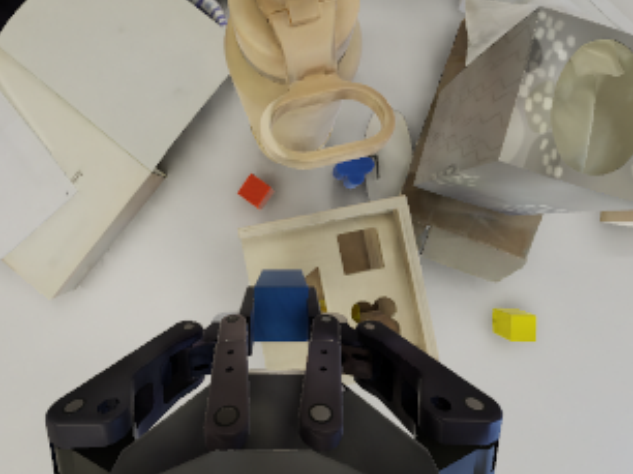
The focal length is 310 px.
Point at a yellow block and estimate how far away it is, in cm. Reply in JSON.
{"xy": [503, 326], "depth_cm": 36.6}
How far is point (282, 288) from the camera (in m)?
0.167
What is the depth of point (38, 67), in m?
0.357
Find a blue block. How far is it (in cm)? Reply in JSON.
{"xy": [272, 294], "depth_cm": 16.7}
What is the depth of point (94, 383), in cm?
10.1
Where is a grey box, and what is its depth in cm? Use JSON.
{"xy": [609, 145], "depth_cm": 20.7}
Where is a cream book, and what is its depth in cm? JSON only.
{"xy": [77, 52], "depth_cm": 35.4}
